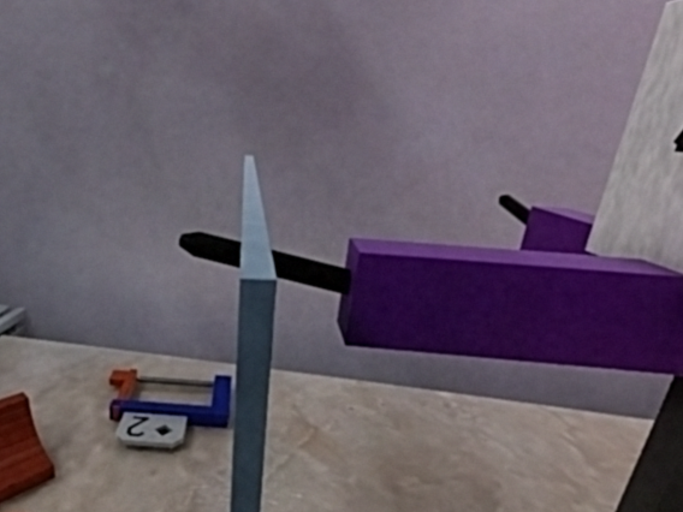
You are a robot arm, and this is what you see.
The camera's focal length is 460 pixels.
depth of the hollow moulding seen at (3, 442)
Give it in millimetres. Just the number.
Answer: 221
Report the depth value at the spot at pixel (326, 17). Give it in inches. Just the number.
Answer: 15.7
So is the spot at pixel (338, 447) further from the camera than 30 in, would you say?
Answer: no
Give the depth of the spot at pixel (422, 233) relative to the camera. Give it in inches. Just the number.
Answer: 17.8
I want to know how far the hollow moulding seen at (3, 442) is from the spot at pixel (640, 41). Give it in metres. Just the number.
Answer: 0.523
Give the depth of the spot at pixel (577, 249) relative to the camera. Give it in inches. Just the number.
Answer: 7.2
